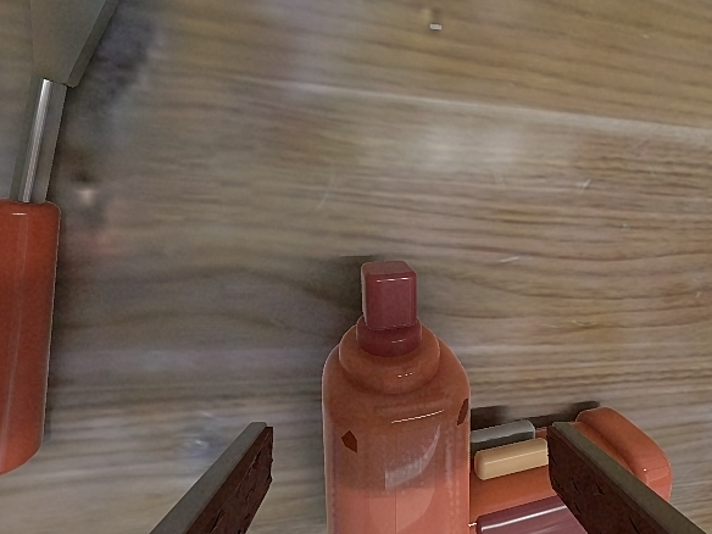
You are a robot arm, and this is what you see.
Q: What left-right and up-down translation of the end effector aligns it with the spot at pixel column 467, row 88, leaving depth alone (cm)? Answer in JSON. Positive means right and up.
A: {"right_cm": 2.4, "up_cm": 12.5}
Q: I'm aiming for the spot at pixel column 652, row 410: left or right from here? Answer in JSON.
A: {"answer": "right"}
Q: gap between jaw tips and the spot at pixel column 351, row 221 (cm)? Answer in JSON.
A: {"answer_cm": 7.9}
